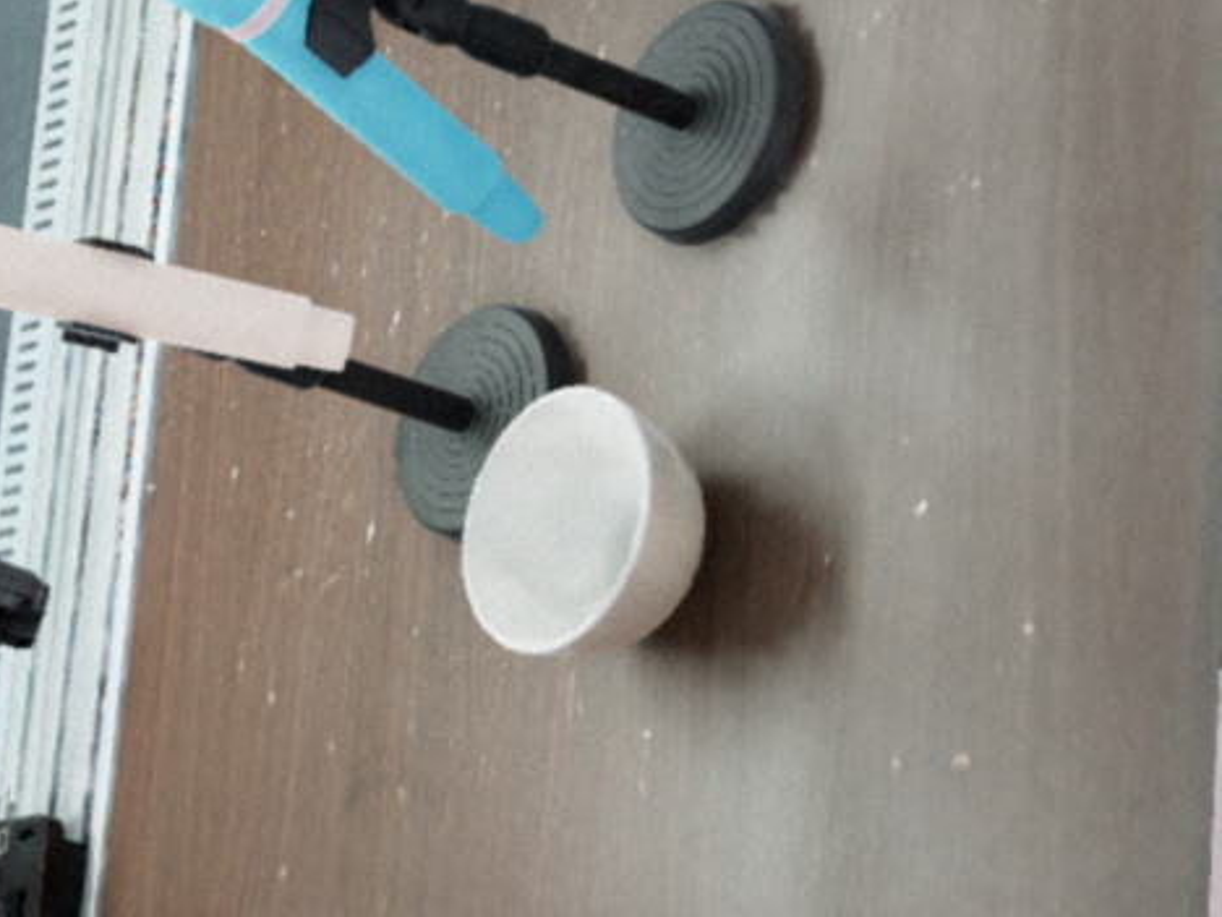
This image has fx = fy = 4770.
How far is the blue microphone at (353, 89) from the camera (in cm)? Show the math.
Real size ~ 3.3 cm
Endpoints: (333, 117), (381, 53)
Apparent size = sqrt((381 - 333)**2 + (117 - 53)**2) = 80 px
Depth = focal length * real size / apparent size = 4770 * 3.3 / 80 = 196.8 cm
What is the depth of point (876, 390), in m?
1.99
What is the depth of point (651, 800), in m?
2.03
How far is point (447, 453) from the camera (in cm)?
217.0
